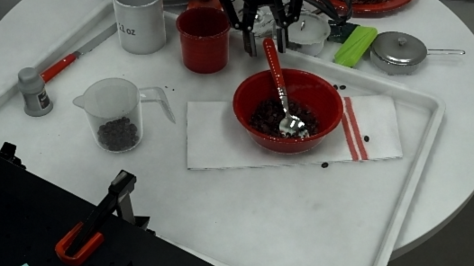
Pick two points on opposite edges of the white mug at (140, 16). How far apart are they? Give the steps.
True size ~ 7.9 cm
Edges: (116, 19), (163, 15)
Apparent size = sqrt((163 - 116)**2 + (19 - 15)**2) = 47 px
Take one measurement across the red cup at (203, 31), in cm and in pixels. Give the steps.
True size ~ 11.4 cm
Edges: (199, 7), (211, 73)
Apparent size = sqrt((211 - 199)**2 + (73 - 7)**2) = 67 px
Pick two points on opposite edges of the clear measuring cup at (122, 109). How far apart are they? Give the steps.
True size ~ 11.5 cm
Edges: (90, 128), (161, 88)
Apparent size = sqrt((161 - 90)**2 + (128 - 88)**2) = 81 px
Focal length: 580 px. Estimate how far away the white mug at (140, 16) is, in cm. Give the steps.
Depth = focal length * true size / apparent size = 580 * 7.9 / 47 = 97.5 cm
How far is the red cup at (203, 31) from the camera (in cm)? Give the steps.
Depth = focal length * true size / apparent size = 580 * 11.4 / 67 = 98.7 cm
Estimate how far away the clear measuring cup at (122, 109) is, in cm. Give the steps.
Depth = focal length * true size / apparent size = 580 * 11.5 / 81 = 82.3 cm
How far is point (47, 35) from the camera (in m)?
1.042
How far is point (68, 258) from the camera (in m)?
0.512
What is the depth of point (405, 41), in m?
1.007
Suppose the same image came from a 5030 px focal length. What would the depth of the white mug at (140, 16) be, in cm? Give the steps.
Depth = focal length * true size / apparent size = 5030 * 7.9 / 47 = 845.5 cm
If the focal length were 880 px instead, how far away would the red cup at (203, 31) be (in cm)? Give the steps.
Depth = focal length * true size / apparent size = 880 * 11.4 / 67 = 149.7 cm
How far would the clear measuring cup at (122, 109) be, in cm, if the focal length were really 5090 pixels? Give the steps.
Depth = focal length * true size / apparent size = 5090 * 11.5 / 81 = 722.7 cm
